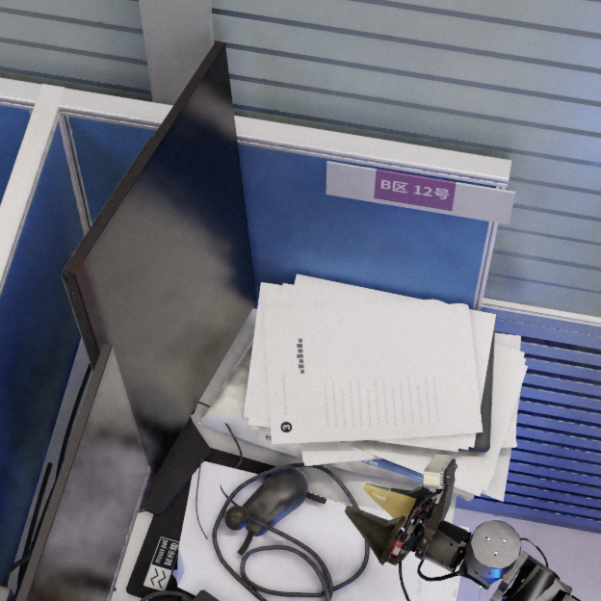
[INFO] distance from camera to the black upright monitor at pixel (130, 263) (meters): 1.87
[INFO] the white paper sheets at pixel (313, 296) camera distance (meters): 2.30
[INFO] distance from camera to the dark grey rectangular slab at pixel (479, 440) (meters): 2.22
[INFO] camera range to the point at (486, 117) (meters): 2.00
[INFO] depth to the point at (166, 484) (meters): 2.29
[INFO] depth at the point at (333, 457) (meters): 2.23
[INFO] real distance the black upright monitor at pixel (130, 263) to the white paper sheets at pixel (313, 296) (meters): 0.49
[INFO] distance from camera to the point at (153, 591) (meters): 2.21
